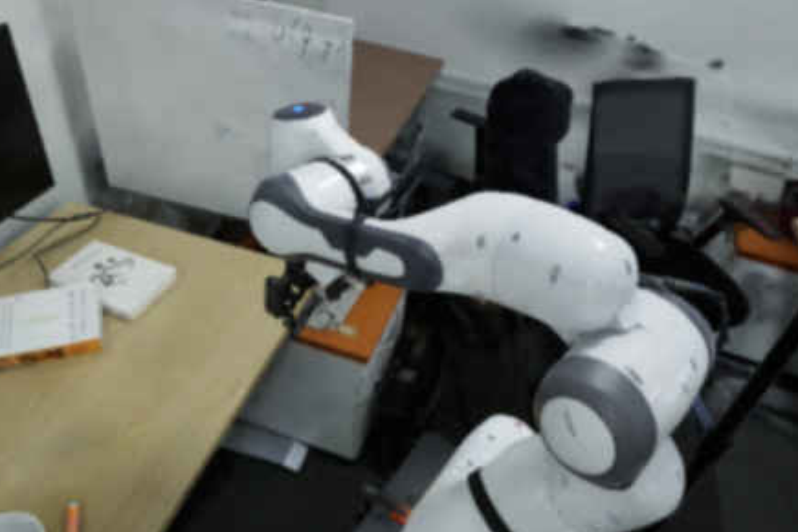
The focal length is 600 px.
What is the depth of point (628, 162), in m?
2.207
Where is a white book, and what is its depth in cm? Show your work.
Location: (138, 279)
Opposite edges: (66, 261), (159, 296)
Apparent size = √((159 - 66)² + (296 - 261)²) = 99 px
Physical size ≈ 23.8 cm
Distance from the camera = focal length × physical size / apparent size = 600 × 23.8 / 99 = 144.2 cm
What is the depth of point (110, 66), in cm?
152.6
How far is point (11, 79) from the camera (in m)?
1.176
